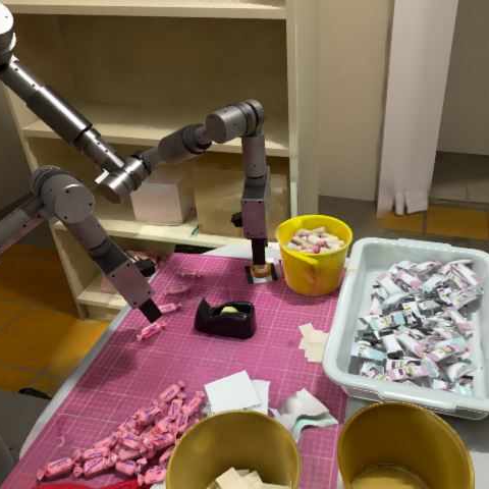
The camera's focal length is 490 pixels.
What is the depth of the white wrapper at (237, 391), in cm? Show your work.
True size ≈ 6.7 cm
Edge pixels: (209, 401), (253, 387)
Apparent size = sqrt((253 - 209)^2 + (401 - 387)^2) = 46 px
Distance from the camera = focal length * true size / apparent size = 490 * 6.7 / 46 = 71.4 cm
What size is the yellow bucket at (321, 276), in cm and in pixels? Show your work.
True size ≈ 17.9 cm
Edge pixels: (313, 215), (313, 295)
Apparent size = 295 - 215 = 80 px
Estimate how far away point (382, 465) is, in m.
0.706
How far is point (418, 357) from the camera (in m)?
0.857
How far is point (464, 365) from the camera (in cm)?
80.3
